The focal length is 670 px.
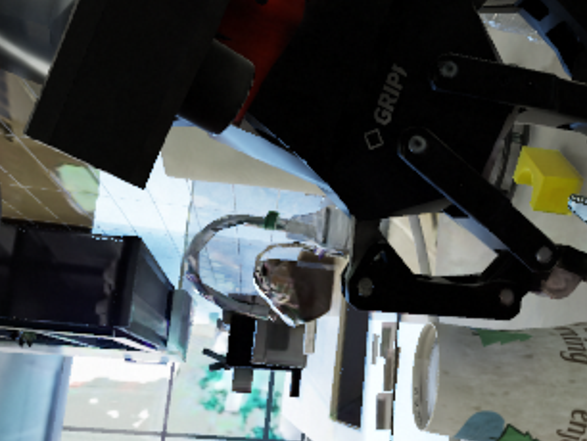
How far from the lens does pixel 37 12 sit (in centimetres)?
19.3

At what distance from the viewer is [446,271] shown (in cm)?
83.3

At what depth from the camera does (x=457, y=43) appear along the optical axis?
21.9 cm

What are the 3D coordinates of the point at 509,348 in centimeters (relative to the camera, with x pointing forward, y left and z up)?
(33.4, -11.3, -6.6)

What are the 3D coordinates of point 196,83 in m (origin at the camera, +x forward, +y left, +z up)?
(0.143, 0.018, 0.027)

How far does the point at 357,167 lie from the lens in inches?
8.62

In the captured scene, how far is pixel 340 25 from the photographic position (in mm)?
194

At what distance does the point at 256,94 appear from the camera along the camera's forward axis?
198 millimetres

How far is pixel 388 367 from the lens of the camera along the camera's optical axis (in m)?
1.023

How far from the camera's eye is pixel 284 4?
0.191 meters

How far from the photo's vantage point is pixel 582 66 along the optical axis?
9.09 inches
